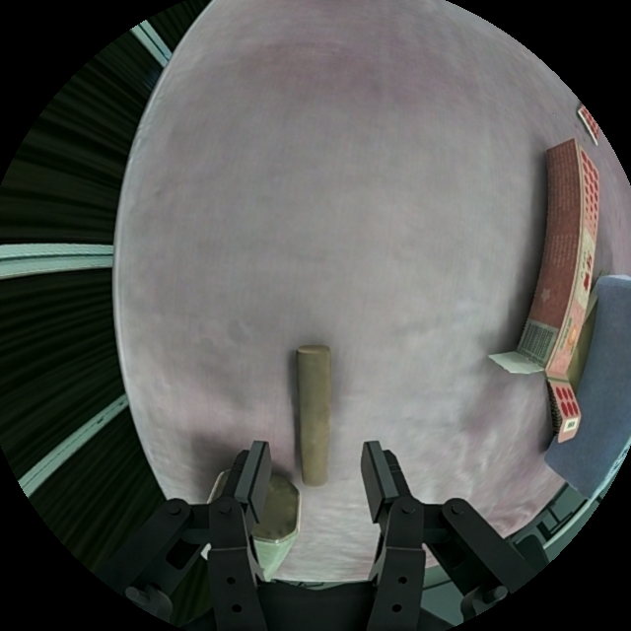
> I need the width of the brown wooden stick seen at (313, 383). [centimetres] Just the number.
1.7
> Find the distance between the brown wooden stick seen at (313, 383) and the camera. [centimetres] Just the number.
11.2
